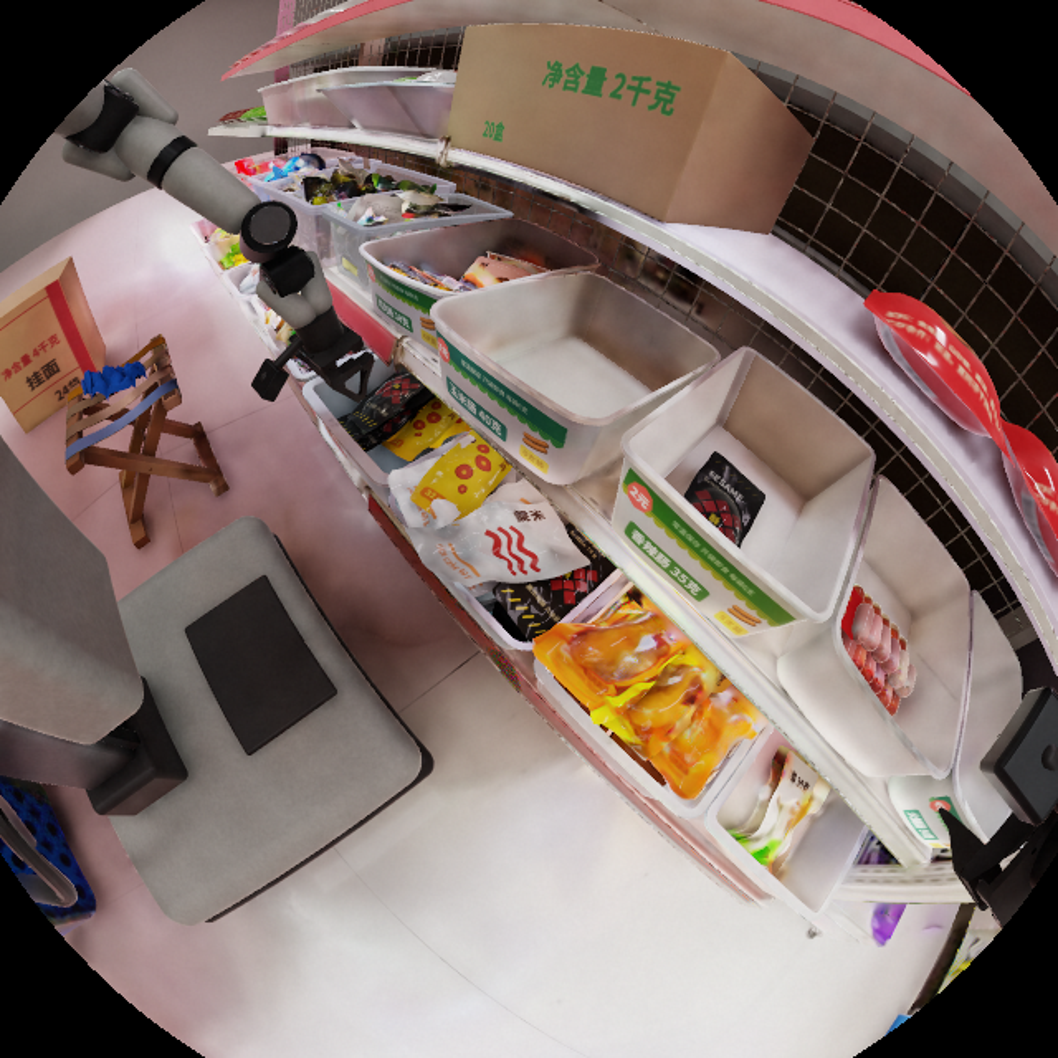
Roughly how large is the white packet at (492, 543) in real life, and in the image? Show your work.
True size ≈ 17.7 cm
Opposite edges: (417, 552), (568, 535)
Apparent size = √((568 - 417)² + (552 - 535)²) = 152 px
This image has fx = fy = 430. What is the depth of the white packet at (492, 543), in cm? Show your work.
Distance from the camera = focal length · true size / apparent size = 430 · 17.7 / 152 = 50.1 cm
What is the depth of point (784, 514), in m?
0.439
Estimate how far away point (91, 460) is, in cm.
46.9
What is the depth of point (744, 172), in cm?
22.8
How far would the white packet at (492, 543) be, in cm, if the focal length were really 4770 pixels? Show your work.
Distance from the camera = focal length · true size / apparent size = 4770 · 17.7 / 152 = 555.5 cm
